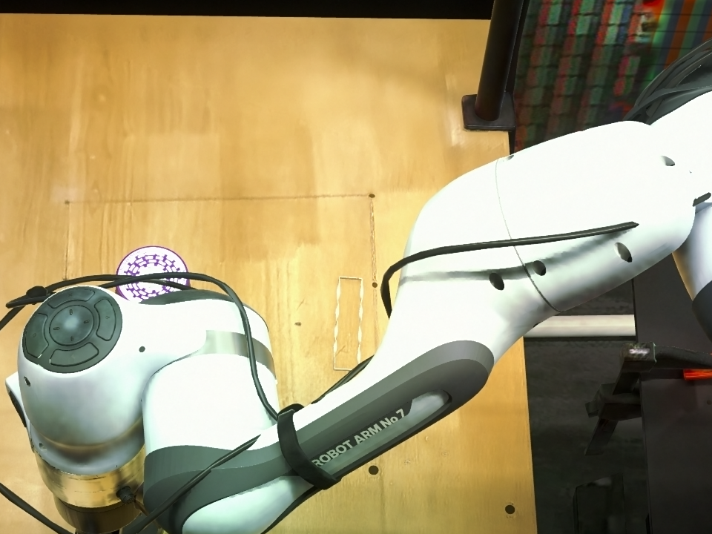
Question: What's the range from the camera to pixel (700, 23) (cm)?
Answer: 259

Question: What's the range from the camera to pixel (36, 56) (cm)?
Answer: 209

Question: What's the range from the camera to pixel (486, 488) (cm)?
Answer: 189

